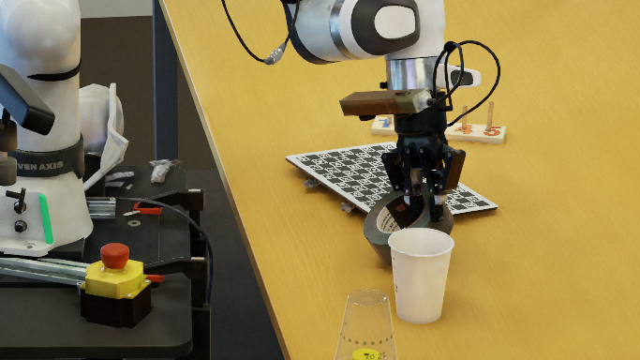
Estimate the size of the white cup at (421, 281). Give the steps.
Real size ≈ 13.1 cm
Edge pixels: (421, 228), (421, 323)
Size in pixels = 323 - 228 = 95 px
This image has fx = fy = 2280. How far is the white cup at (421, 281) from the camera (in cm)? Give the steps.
Distance from the camera = focal length * real size / size in pixels = 2280 * 13.1 / 95 = 314.4 cm
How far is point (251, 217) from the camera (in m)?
3.40
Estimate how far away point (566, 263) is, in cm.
327.5
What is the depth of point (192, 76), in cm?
394.9
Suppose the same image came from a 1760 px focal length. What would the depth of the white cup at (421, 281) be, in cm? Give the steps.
Distance from the camera = focal length * real size / size in pixels = 1760 * 13.1 / 95 = 242.7 cm
